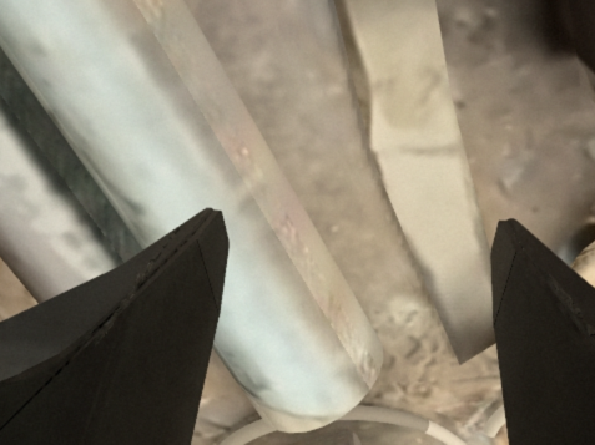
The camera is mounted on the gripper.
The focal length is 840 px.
How far is it, along the gripper's heading, from the fingertips to the beige-grey strip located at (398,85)?
approximately 9.6 cm
How far to the side of the end effector does the beige-grey strip lie?
right by 1.0 cm
Approach-axis distance from fingertips to point (212,72), please.
approximately 7.1 cm
Would a 3.4 cm advance of the TCP along its approach vector fall short of point (434,207)?
yes
Tell me the sideways offset of point (434,207) relative to the end effector.
right by 2.4 cm
Which way is point (212,72), left or right of the gripper jaws?
left
